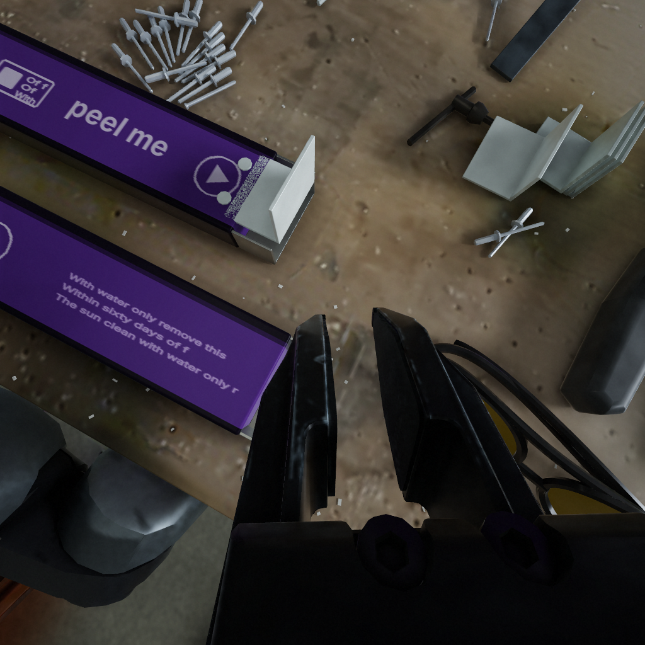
1. Not the pixel distance, the real one: how far is the long purple beam at <121, 150> from the angle bracket at <502, 170>? I need it in millimetres.
The distance of the long purple beam at <121, 150> from the angle bracket at <502, 170> is about 224 mm.
2. delta depth the long purple beam at <121, 150> vs the black glasses at <593, 490>? I need it in millimetres.
From the viewpoint, the long purple beam at <121, 150> is farther than the black glasses at <593, 490> by approximately 34 mm.
3. Can you tell how far the angle bracket at <502, 170> is from the camera? I need it in millimetres.
In camera coordinates, the angle bracket at <502, 170> has a depth of 201 mm.
4. Given the spot at <161, 487> and the spot at <126, 154>, return the one farther from the camera.
Of the spot at <161, 487> and the spot at <126, 154>, the one with the larger depth is the spot at <161, 487>.
5. Give me the depth of the spot at <79, 565>. I need it in millimetres.
Along the camera's viewing axis, the spot at <79, 565> is 223 mm out.
6. Tell me the distance between the camera and the spot at <10, 283>. I need it in millimetres.
From the lens, the spot at <10, 283> is about 162 mm away.
